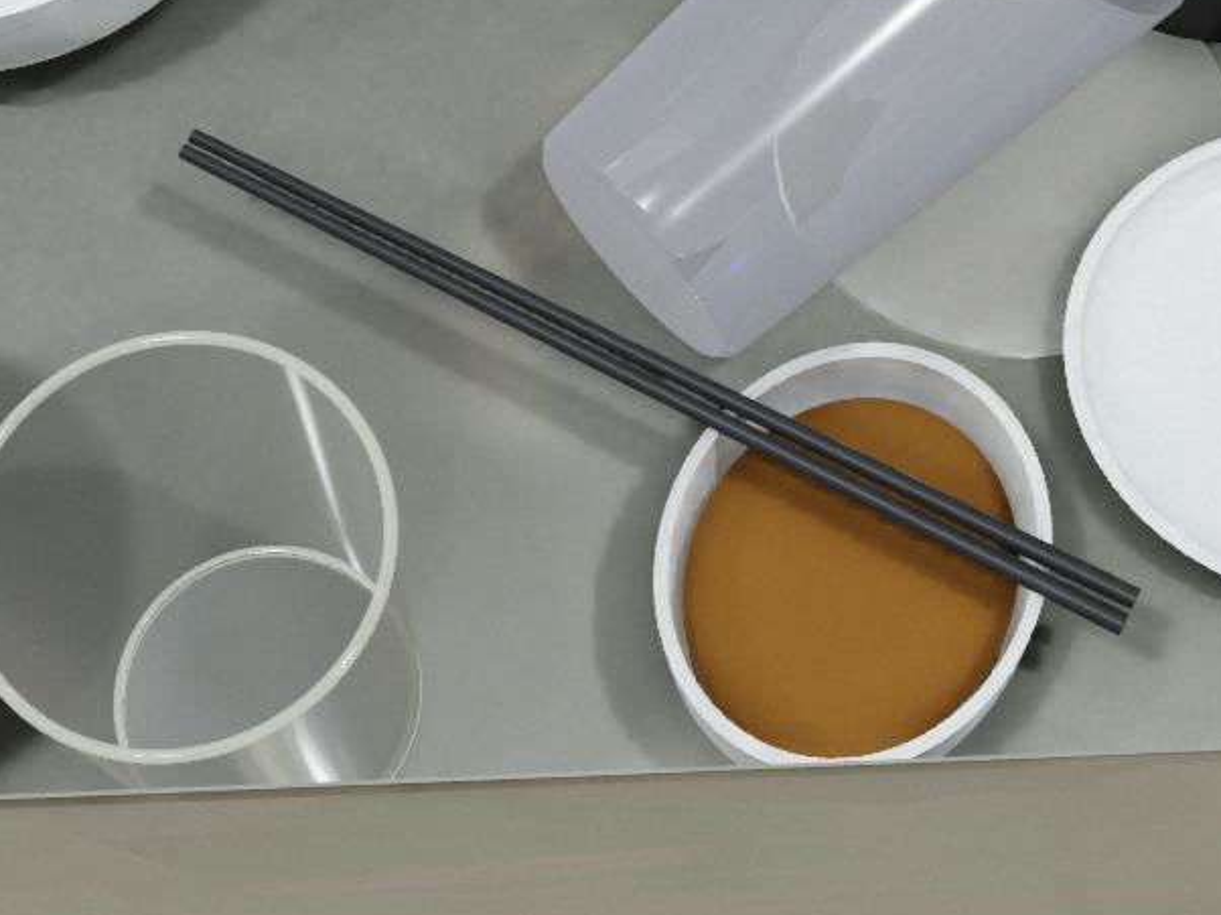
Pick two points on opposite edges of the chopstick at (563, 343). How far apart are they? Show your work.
Actual span ~ 23.5 cm
Edge pixels: (179, 152), (1124, 624)
Span in the image = sqrt((1124 - 179)**2 + (624 - 152)**2) = 1056 px
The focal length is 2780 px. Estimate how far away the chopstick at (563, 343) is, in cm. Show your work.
Distance = focal length * actual span / span in the image = 2780 * 23.5 / 1056 = 61.9 cm
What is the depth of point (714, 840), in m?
0.415
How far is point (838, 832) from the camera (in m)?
0.413
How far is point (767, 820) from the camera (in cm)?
41.5
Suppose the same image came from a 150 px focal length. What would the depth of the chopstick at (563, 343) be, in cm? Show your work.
Distance = focal length * actual span / span in the image = 150 * 23.5 / 1056 = 3.3 cm
